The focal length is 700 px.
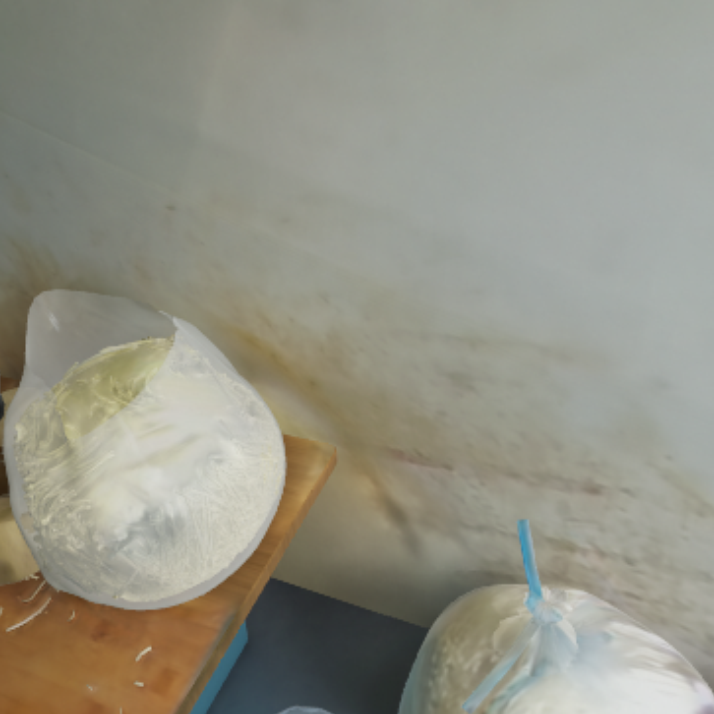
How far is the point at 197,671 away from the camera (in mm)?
497

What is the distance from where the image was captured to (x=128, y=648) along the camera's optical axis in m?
0.514

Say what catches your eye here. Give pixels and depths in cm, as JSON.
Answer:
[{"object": "large clear plastic bag", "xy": [199, 522], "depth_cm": 48.8}]

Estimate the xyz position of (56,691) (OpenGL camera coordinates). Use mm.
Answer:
(-218, -242, -485)

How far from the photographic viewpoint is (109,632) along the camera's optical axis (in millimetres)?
526

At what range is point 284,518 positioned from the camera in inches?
24.43

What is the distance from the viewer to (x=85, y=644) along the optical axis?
0.517m

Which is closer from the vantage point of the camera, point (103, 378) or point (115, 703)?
point (115, 703)

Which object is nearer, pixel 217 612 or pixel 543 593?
pixel 217 612

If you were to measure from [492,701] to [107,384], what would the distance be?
1.292 ft

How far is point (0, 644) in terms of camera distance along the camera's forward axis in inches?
20.42

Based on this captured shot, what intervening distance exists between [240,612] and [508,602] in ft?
0.809

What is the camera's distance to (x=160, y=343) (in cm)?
62.4

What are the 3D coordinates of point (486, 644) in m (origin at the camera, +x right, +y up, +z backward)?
(0.104, -0.240, -0.614)

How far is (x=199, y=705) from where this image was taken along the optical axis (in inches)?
28.33

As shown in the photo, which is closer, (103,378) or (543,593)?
(103,378)

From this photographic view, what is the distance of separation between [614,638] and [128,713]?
15.19 inches

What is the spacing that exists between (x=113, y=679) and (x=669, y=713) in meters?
0.410
